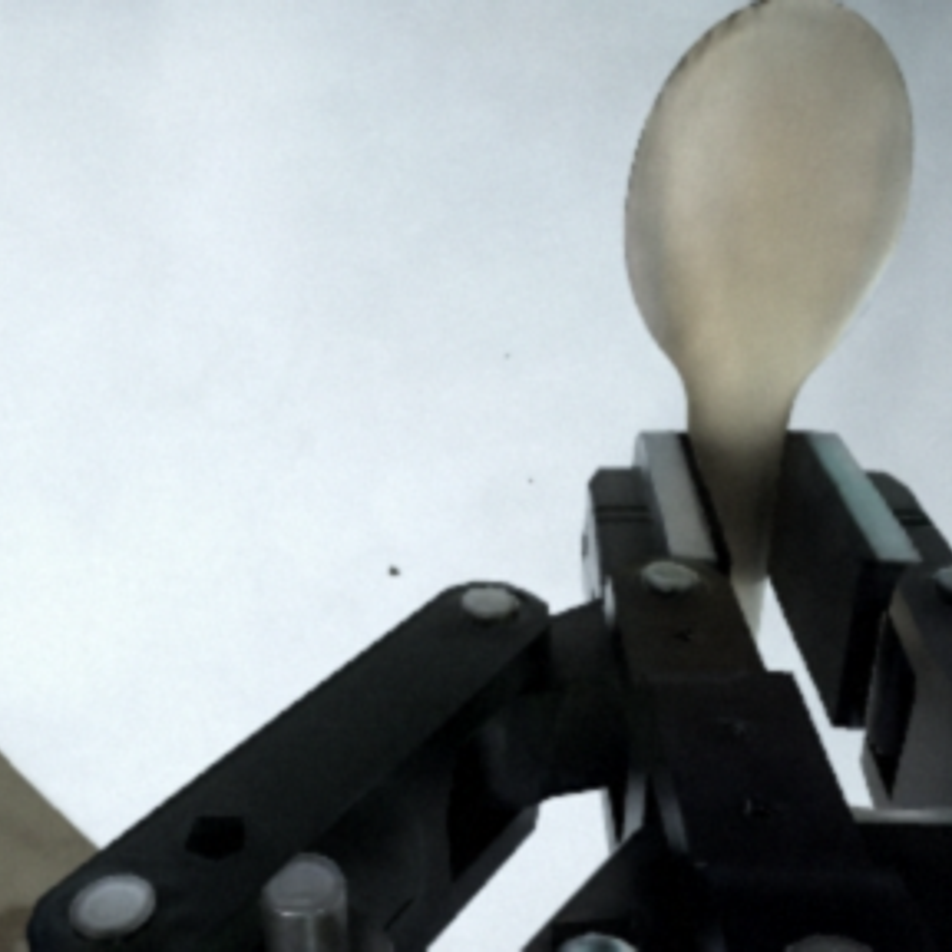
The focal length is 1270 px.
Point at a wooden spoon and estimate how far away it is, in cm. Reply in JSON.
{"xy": [771, 94], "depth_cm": 14.5}
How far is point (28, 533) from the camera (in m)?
0.324
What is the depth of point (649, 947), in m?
0.086
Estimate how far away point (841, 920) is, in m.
0.075
